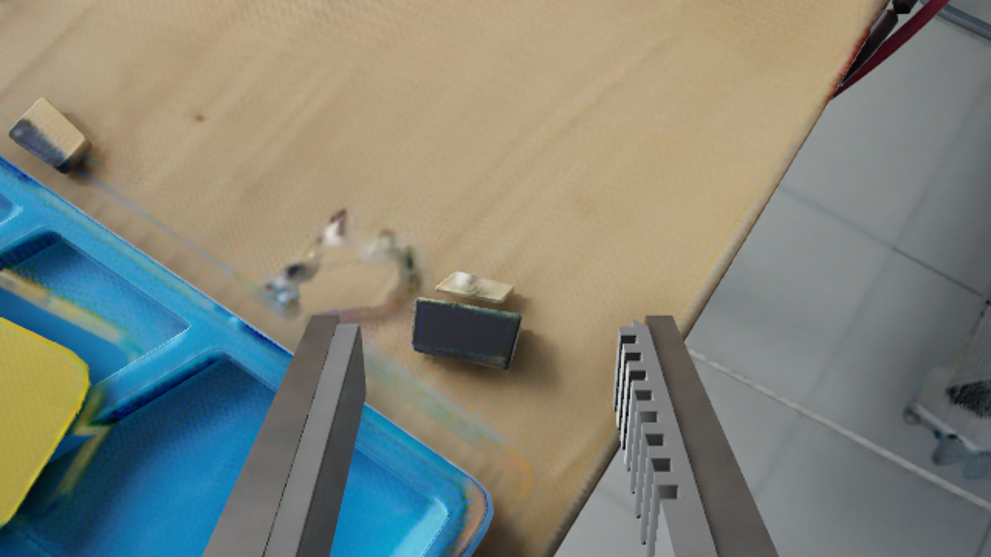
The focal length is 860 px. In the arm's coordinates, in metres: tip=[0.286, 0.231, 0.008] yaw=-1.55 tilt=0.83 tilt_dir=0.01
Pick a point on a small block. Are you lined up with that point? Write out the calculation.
Small block: at (59, 153)
Where the gripper would land if it went straight down: (492, 386)
Offset right in the picture: about -0.071 m
Offset up in the picture: about 0.038 m
Picture right, in the arm's axes = (cos(yaw), sin(yaw)) = (cos(-1.55), sin(-1.55)) = (0.021, -1.000)
Picture up, in the arm's axes = (-sin(yaw), cos(yaw)) = (1.000, 0.021)
Move = offset right * picture right + offset up * picture up = -0.071 * (0.021, -1.000) + 0.038 * (1.000, 0.021) = (0.037, 0.072) m
New position = tip + move = (0.286, 0.231) + (0.037, 0.072) = (0.323, 0.303) m
Length of the move = sqrt(0.037^2 + 0.072^2) = 0.081 m
Lined up (within 0.02 m)? 0.081 >= 0.02, so no
